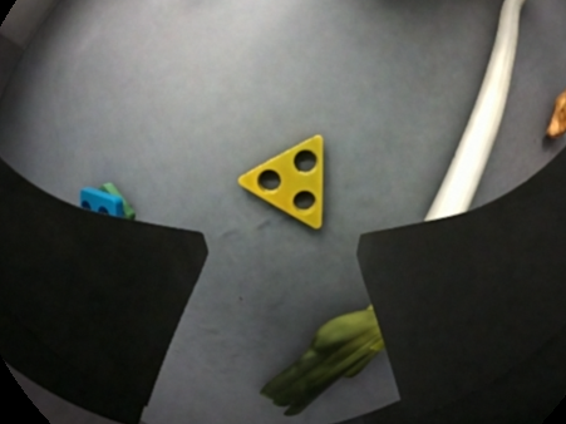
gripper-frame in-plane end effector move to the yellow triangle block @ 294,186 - Right: 0.5 centimeters, then up: 0.7 centimeters.
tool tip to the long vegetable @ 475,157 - 11.9 centimeters.
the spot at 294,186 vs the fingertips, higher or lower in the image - Higher.
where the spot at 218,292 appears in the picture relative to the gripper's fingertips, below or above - Below.
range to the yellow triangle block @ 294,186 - 12.2 centimeters.
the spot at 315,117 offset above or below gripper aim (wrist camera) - Up: 4.0 centimeters.
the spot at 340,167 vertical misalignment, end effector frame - Up: 1.3 centimeters.
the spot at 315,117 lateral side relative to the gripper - Right.
